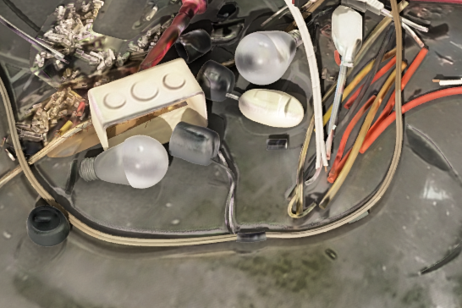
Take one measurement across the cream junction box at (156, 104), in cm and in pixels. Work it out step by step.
True span ≈ 10.9 cm
Edge pixels: (94, 127), (202, 89)
Span in pixels = √((202 - 94)² + (127 - 89)²) = 114 px
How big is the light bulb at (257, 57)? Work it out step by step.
True span ≈ 6.0 cm
Edge pixels: (235, 59), (294, 56)
Span in pixels = √((294 - 235)² + (59 - 56)²) = 59 px
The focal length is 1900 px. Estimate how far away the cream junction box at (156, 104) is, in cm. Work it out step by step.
Depth = focal length · true span / span in pixels = 1900 · 10.9 / 114 = 181.7 cm
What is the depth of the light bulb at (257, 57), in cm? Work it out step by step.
Depth = focal length · true span / span in pixels = 1900 · 6.0 / 59 = 193.2 cm
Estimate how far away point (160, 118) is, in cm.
186.3
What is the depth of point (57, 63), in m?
1.910
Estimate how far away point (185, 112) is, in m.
1.866
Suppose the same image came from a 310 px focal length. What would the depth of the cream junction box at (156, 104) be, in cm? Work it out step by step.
Depth = focal length · true span / span in pixels = 310 · 10.9 / 114 = 29.6 cm
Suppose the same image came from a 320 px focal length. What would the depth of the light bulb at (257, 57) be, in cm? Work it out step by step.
Depth = focal length · true span / span in pixels = 320 · 6.0 / 59 = 32.5 cm
